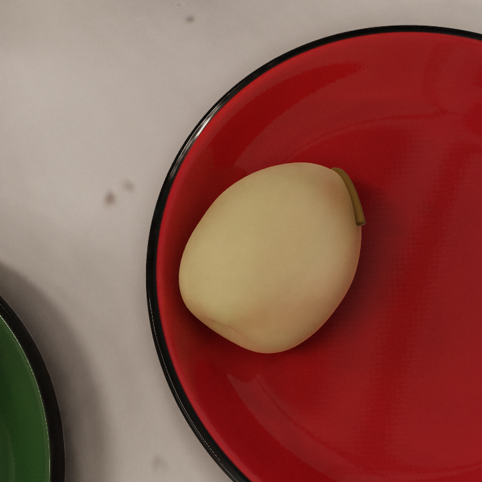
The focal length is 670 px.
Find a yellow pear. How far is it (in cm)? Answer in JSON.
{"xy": [274, 302], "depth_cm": 26.5}
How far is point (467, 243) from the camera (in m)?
0.327
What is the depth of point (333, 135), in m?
0.349
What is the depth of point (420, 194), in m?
0.336
